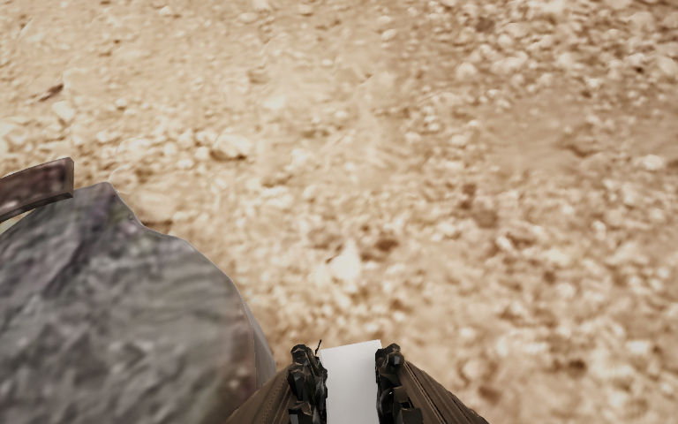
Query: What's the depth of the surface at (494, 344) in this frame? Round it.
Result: 13 cm
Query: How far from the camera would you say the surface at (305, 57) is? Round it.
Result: 17 cm
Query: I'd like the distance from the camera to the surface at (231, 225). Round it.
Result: 15 cm
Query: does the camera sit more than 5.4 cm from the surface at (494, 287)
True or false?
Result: true
